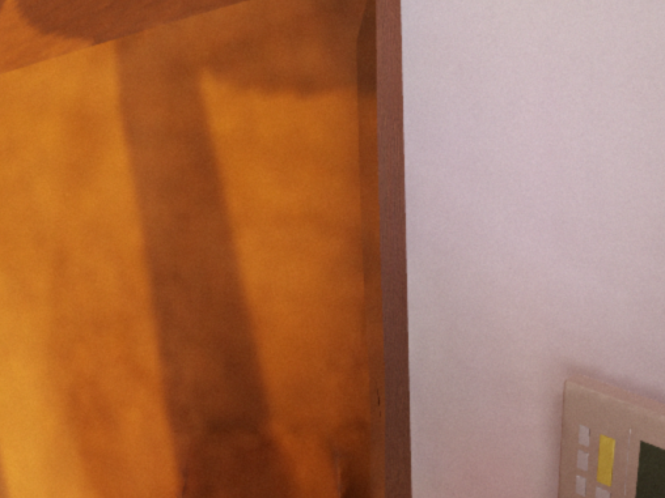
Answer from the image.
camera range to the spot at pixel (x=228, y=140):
0.083 m
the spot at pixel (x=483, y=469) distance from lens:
0.728 m
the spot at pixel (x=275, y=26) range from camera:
0.085 m
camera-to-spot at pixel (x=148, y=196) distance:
0.083 m
